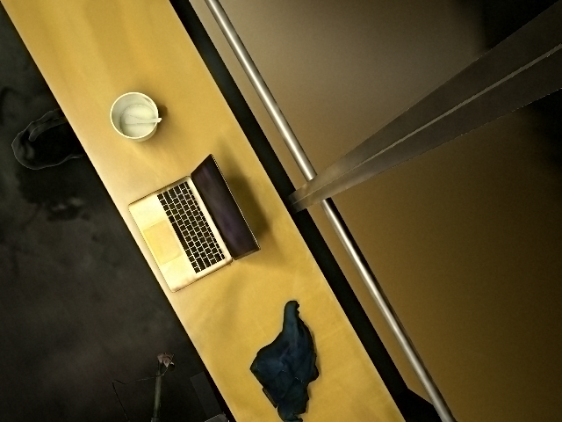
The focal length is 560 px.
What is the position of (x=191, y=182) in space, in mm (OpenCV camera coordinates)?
(-277, -89, 1751)

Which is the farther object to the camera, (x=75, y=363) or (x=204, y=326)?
(x=75, y=363)

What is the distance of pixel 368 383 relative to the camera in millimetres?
1785

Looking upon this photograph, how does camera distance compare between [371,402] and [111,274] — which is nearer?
[371,402]

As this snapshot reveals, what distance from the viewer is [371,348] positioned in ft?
8.283

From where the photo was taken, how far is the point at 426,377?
162.1cm

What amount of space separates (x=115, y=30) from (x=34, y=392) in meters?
1.538

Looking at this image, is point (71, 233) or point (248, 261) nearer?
point (248, 261)

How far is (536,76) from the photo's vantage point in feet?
1.618

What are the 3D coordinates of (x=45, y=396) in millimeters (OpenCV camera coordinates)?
(-989, 775, 2362)

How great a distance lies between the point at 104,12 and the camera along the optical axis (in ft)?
5.795

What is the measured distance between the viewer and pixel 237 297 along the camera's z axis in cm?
175.3

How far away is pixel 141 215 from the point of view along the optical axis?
5.654 feet

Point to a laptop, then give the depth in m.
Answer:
(162, 218), 1.731 m

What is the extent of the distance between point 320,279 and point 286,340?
220 mm

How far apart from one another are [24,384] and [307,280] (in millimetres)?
1386

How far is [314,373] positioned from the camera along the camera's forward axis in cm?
172.2

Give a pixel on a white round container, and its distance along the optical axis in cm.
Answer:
(128, 105), 173.5 cm

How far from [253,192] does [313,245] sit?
2.645 feet

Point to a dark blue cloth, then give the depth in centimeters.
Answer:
[281,357], 170.3 centimeters
